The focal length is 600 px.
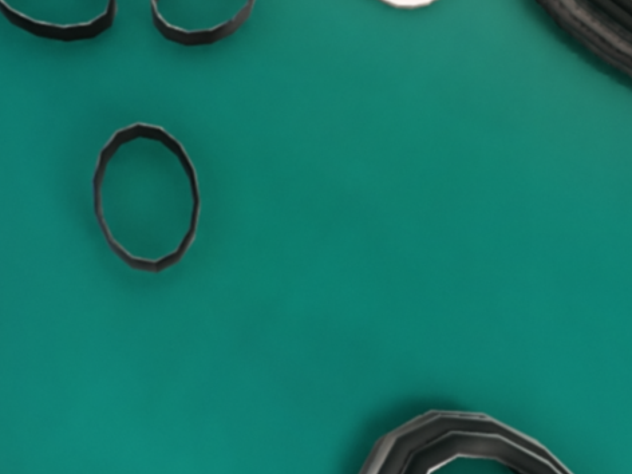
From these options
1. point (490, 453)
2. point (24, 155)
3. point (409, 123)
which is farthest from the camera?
point (409, 123)

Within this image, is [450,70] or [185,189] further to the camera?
[450,70]

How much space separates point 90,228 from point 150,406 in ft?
0.118

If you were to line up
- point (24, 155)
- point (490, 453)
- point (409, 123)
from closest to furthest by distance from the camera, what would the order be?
point (490, 453)
point (24, 155)
point (409, 123)

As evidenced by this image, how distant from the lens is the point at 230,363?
0.112m

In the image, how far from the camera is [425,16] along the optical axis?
0.502 feet

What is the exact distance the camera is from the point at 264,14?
143mm

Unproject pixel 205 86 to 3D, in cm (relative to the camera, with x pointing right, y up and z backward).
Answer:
(-2.5, 3.4, -13.3)

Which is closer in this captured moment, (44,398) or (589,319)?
(44,398)

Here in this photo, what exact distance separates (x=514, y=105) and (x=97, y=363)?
0.112 m

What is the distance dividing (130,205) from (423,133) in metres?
0.068

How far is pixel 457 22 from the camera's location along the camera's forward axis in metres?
0.154

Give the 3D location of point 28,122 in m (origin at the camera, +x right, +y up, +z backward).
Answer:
(-0.059, 0.024, -0.121)

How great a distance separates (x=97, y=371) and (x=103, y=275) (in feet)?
0.059

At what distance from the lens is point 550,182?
141 mm

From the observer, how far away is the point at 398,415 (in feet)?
0.376

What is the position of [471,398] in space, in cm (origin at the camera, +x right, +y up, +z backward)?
(3.0, -3.1, -11.9)

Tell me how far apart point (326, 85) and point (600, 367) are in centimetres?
8.5

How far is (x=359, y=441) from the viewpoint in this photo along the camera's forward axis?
11.2 cm

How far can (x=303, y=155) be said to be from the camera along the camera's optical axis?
0.131 metres

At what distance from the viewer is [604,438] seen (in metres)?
0.121

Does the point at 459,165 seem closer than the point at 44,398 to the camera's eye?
No

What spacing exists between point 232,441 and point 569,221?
89mm
